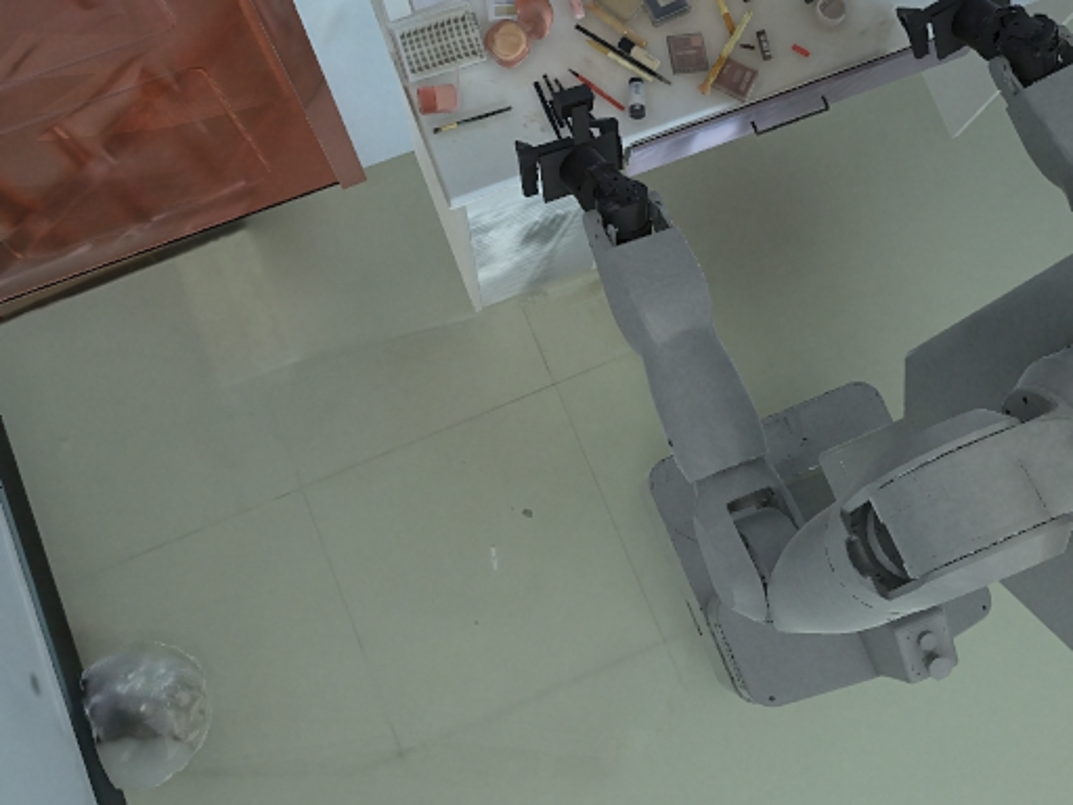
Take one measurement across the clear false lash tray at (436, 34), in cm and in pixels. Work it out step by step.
Real size ≈ 14.3 cm
Edge pixels: (392, 43), (477, 18)
Apparent size = √((477 - 392)² + (43 - 18)²) = 89 px
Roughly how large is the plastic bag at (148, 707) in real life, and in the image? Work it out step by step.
Real size ≈ 28.1 cm
Edge pixels: (129, 643), (169, 777)
Apparent size = √((169 - 129)² + (777 - 643)²) = 140 px
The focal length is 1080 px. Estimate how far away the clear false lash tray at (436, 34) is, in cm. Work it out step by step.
Distance from the camera = focal length · real size / apparent size = 1080 · 14.3 / 89 = 173.5 cm
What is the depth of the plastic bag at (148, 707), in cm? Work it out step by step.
Distance from the camera = focal length · real size / apparent size = 1080 · 28.1 / 140 = 216.8 cm
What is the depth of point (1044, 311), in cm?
82.8
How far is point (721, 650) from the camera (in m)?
2.060
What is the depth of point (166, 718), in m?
2.168
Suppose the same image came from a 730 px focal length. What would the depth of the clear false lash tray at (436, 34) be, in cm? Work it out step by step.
Distance from the camera = focal length · real size / apparent size = 730 · 14.3 / 89 = 117.3 cm
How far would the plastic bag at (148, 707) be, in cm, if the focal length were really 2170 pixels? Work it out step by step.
Distance from the camera = focal length · real size / apparent size = 2170 · 28.1 / 140 = 435.6 cm
